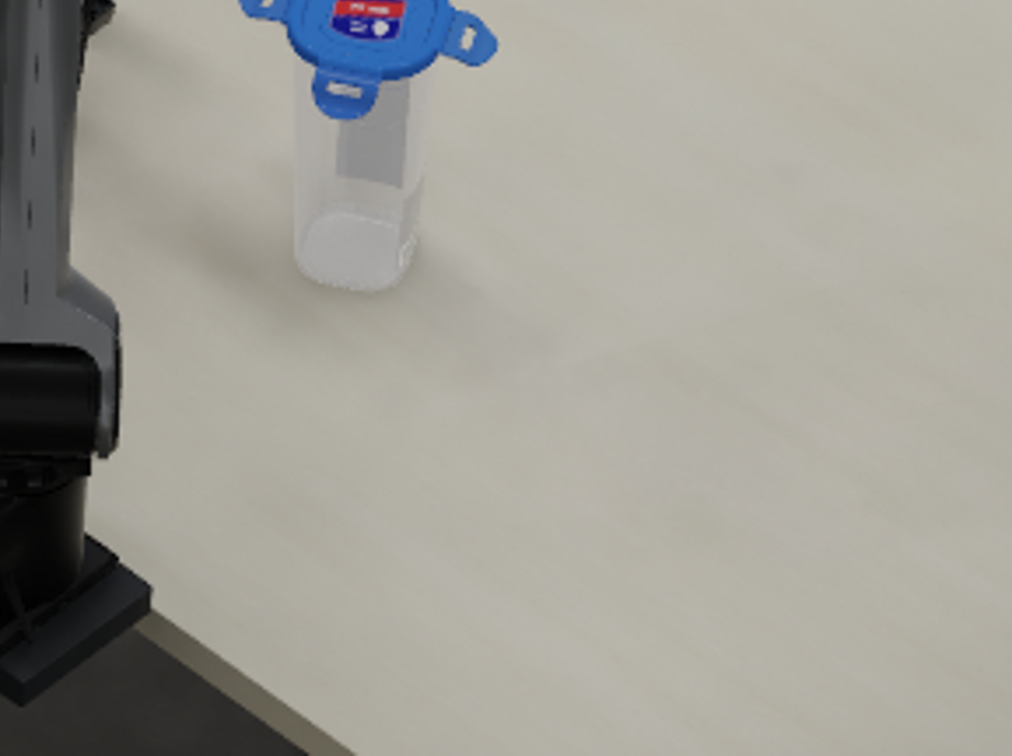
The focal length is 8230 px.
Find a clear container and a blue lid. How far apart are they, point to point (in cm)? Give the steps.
Clear container: pixel (355, 194), depth ≈ 425.2 cm
Blue lid: pixel (365, 1), depth ≈ 421.7 cm
Difference in the image plane ≈ 10.0 cm
Depth difference = 425.2 - 421.7 = 3.5 cm
Straight-line distance = √(difference in the image plane² + depth difference²) = √(10.0² + 3.5²) = 10.6 cm
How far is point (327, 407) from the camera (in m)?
4.245
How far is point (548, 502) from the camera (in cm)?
419.9
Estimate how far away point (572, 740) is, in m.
4.082
